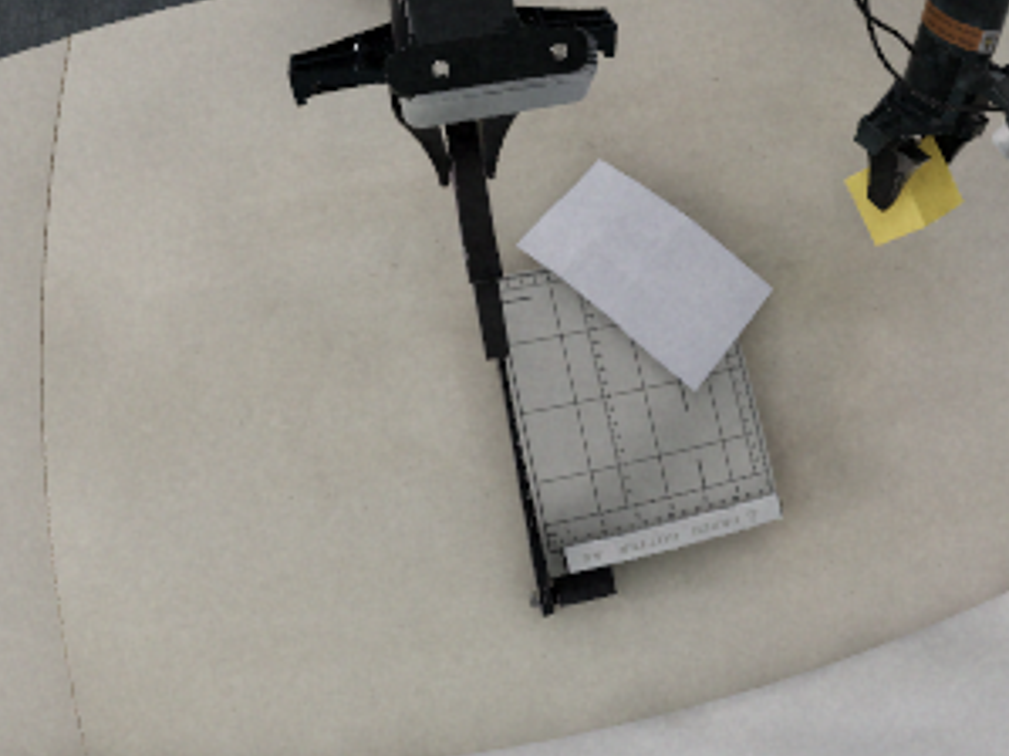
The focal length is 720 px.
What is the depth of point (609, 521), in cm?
48.2
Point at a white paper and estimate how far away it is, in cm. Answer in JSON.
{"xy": [636, 251], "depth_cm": 53.4}
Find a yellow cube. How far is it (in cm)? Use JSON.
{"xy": [929, 197], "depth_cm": 47.6}
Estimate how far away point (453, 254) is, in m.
0.568
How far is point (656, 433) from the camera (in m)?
0.500
